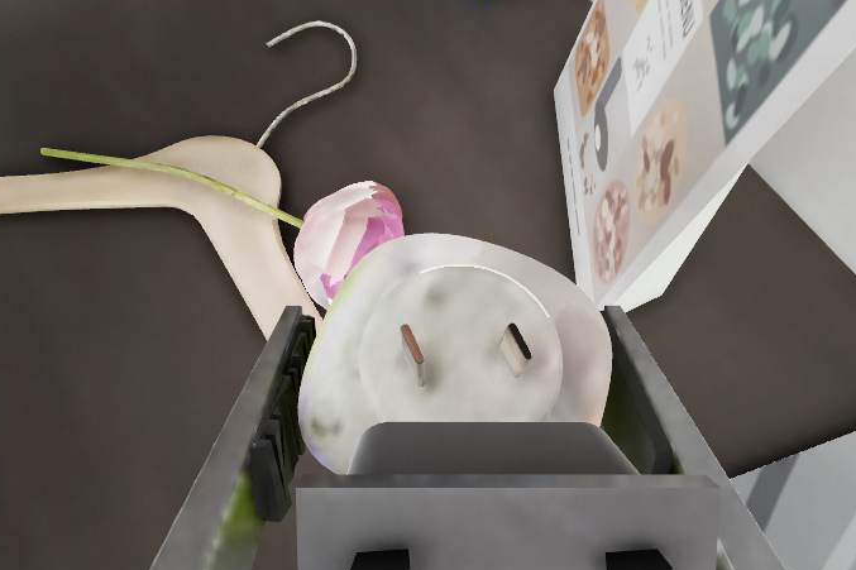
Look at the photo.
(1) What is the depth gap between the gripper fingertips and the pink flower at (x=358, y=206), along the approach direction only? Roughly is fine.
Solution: 11 centimetres
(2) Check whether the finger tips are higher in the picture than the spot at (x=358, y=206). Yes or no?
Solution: no
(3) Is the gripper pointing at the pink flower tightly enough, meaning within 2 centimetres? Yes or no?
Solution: no
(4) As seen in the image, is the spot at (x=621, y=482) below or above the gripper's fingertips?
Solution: below
